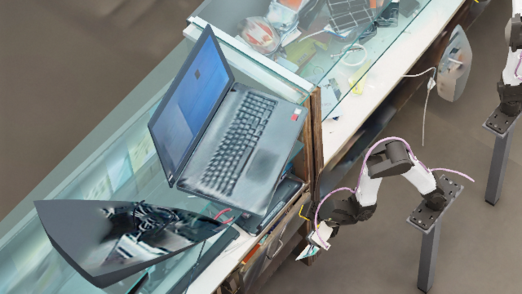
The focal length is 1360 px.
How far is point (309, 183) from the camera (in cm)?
438.2
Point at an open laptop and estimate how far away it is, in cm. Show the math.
Pixel: (232, 162)
Edges: (166, 91), (286, 163)
Size in pixels = √((286 - 166)² + (163 - 91)²) = 140 px
Physical size ≈ 41.3 cm
Depth = focal length × physical size / size in pixels = 1360 × 41.3 / 140 = 401.2 cm
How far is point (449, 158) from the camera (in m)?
5.09
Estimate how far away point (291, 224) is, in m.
4.44
